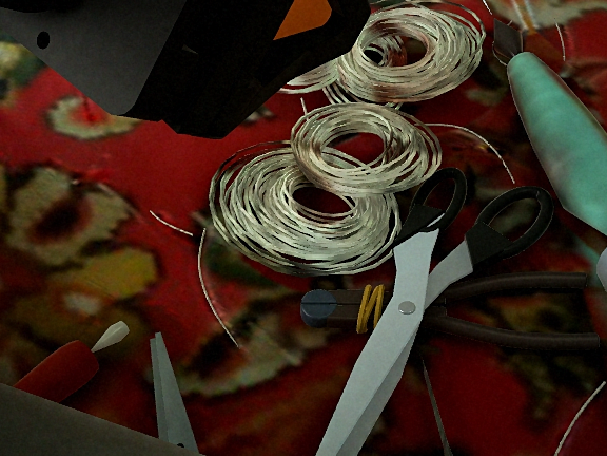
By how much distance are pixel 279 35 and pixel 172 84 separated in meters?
0.094

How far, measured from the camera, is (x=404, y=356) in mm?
352

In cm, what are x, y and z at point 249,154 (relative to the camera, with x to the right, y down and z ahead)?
(-2.1, -2.8, 42.0)

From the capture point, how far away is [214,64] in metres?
0.246

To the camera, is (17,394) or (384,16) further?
(384,16)

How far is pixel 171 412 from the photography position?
350 mm

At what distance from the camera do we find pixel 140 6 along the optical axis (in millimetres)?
233

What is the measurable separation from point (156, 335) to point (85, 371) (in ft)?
0.091

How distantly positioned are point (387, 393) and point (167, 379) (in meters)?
0.072

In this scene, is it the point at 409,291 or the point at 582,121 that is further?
the point at 582,121

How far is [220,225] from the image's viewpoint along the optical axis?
394 mm

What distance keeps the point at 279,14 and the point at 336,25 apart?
0.198 feet

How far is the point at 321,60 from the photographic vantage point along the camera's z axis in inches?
12.08

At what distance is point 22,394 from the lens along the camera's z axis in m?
0.147

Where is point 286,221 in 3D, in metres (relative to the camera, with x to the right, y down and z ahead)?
(-0.006, -0.002, 0.397)

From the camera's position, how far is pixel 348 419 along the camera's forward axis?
1.093 feet

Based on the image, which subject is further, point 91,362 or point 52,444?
point 91,362
